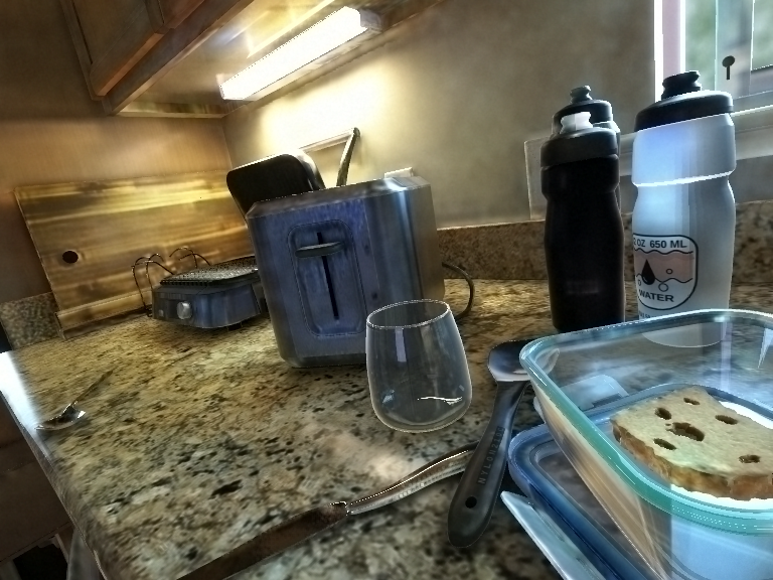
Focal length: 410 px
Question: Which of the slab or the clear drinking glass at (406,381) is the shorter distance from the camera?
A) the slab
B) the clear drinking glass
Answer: B) the clear drinking glass

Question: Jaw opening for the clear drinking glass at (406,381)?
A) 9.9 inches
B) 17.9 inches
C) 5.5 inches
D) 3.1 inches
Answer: D) 3.1 inches

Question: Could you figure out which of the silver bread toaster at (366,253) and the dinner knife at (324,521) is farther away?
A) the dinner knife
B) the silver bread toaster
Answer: B) the silver bread toaster

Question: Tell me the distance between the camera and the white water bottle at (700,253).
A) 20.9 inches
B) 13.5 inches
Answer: B) 13.5 inches

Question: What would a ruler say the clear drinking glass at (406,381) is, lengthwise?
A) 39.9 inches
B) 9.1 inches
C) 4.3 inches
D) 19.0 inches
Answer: C) 4.3 inches

